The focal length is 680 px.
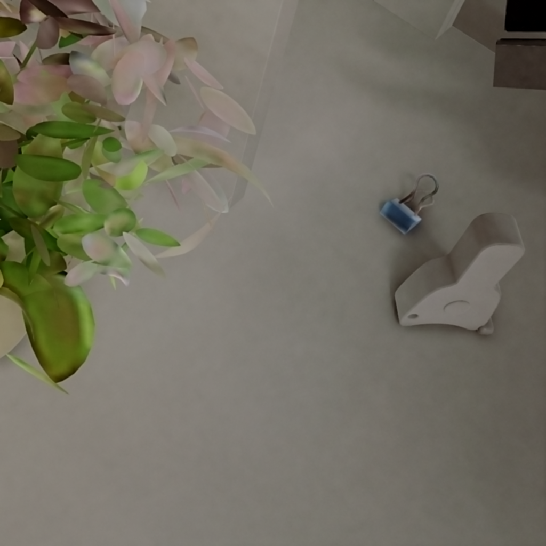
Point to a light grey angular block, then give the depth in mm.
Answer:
(452,298), 374 mm

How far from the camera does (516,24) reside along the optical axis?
1.169ft

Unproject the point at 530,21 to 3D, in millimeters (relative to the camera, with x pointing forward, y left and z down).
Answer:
(352, -134, -131)

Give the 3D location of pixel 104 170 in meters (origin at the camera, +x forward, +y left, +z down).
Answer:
(0.259, 0.065, -0.039)

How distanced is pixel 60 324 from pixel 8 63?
0.105 meters

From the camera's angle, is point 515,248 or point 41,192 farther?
point 515,248

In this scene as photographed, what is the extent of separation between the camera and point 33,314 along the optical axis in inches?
9.70

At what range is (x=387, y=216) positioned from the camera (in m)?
0.440

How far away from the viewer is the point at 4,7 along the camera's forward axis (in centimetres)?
28.9

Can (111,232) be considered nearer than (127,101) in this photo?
No

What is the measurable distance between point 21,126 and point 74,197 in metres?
0.043

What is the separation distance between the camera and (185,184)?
1.024 ft

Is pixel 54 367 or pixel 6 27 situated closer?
pixel 54 367

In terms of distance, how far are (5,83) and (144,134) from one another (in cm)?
5.4

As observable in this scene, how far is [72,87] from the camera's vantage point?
0.230 meters

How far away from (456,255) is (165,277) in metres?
0.183

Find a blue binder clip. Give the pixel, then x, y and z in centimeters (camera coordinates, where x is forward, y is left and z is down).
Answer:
(399, 218), at (43.5, -8.1, -3.5)

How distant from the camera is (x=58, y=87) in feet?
0.848

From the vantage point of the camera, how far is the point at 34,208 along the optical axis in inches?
10.12
